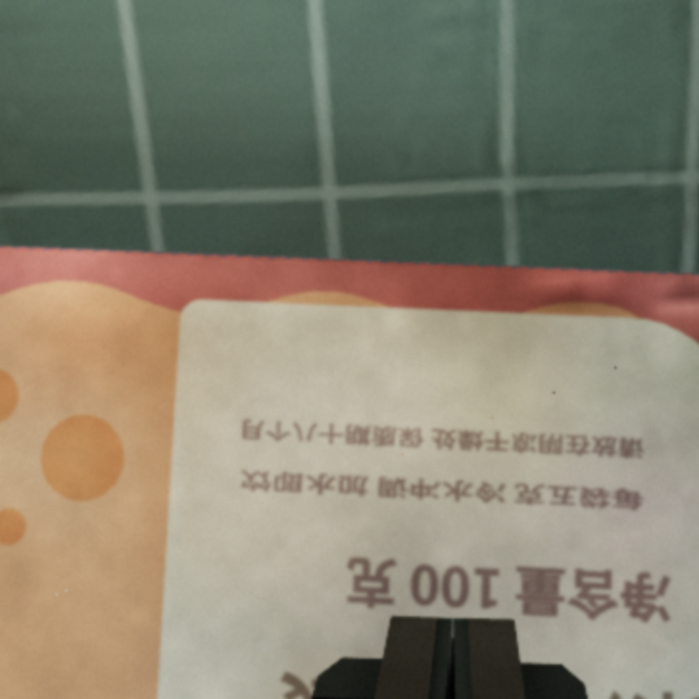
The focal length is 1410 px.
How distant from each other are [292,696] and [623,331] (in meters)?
0.072

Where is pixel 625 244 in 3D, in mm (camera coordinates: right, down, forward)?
(60, -23, 305)

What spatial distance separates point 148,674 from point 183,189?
0.439ft

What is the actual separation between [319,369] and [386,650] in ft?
0.245

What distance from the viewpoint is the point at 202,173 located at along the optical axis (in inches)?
12.11

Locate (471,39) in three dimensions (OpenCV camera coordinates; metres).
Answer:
(0.025, -0.063, 0.289)

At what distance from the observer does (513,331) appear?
0.209 metres

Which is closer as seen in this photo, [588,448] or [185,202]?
[588,448]

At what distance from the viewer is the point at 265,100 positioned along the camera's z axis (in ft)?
0.981

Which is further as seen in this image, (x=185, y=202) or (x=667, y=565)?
(x=185, y=202)

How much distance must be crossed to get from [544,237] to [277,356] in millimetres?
111

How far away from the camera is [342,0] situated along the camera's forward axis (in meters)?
0.288

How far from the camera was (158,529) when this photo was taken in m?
0.208

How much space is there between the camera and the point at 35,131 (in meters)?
0.307

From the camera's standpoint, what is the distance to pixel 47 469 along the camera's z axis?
211mm

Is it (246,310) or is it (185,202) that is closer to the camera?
(246,310)

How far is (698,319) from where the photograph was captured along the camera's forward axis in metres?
0.207

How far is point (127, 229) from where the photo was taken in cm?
31.5

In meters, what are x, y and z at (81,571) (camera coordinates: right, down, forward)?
(-0.039, 0.032, 0.207)

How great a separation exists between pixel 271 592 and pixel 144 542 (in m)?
0.020

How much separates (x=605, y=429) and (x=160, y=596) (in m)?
0.070
